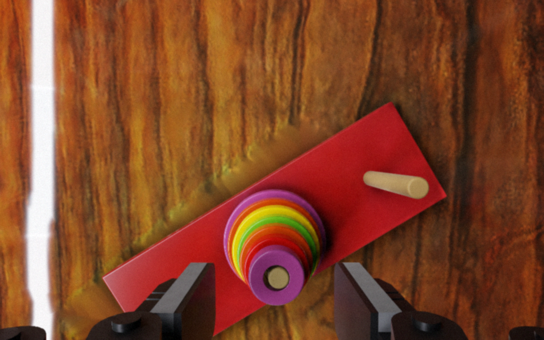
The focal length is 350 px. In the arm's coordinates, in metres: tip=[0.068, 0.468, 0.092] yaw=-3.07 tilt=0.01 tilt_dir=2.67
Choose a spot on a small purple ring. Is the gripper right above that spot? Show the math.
Small purple ring: pixel (256, 274)
Going straight down, the gripper lands at: (274, 275)
Offset right in the picture ≈ -0.006 m
Offset up in the picture ≈ -0.001 m
Picture right, in the arm's axes = (cos(yaw), sin(yaw)) = (cos(-3.07), sin(-3.07)) = (-0.997, -0.072)
Picture up, in the arm's axes = (-sin(yaw), cos(yaw)) = (0.072, -0.997)
Move = offset right × picture right + offset up × picture up = -0.006 × (-0.997, -0.072) + (-0.001) × (0.072, -0.997) = (0.006, 0.001) m
Target = tip + move = (0.068, 0.468) + (0.006, 0.001) = (0.074, 0.469) m
Distance to move = √(0.006² + 0.001²) = 0.006 m
Lined up (within 0.02 m)? 0.006 < 0.02, so yes
